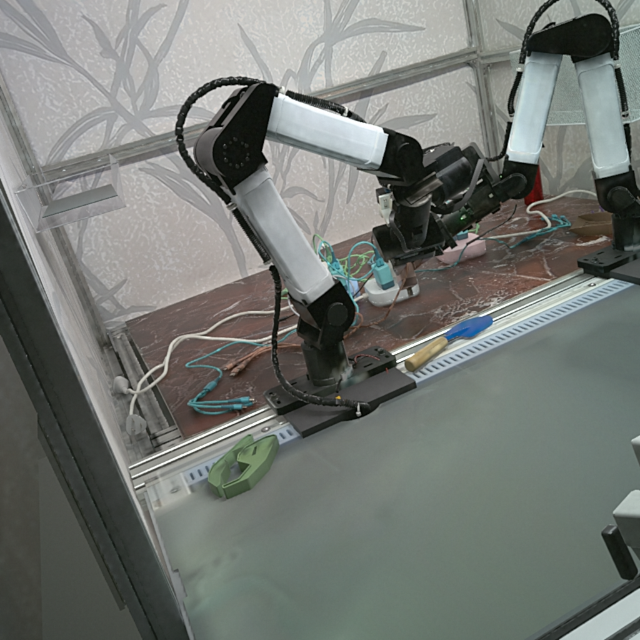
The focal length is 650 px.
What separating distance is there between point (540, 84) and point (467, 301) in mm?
383

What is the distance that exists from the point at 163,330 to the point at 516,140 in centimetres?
83.7

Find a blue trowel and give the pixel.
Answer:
(460, 330)

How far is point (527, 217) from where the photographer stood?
1566 millimetres

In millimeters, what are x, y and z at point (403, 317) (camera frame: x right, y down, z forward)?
(152, -5, 1196)

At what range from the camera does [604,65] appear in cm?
103.8

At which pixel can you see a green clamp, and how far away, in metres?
(260, 459), 0.836 metres

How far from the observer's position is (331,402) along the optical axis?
0.896 m

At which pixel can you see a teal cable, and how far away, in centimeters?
(235, 407), 100.7 centimeters

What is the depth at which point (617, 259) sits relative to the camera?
1.121 metres

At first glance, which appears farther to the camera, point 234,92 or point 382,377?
point 382,377

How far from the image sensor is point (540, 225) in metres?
1.485

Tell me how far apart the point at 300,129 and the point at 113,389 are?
0.694 metres

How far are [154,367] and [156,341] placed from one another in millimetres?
146

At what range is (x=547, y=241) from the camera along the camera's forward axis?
137.7cm

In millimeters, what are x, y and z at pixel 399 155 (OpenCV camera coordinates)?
(110, -228, 907)

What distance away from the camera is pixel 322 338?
92.1 centimetres

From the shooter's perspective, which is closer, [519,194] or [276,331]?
[276,331]

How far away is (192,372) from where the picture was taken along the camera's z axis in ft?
3.939

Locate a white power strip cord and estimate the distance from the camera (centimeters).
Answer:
[120,387], 126.8 centimeters
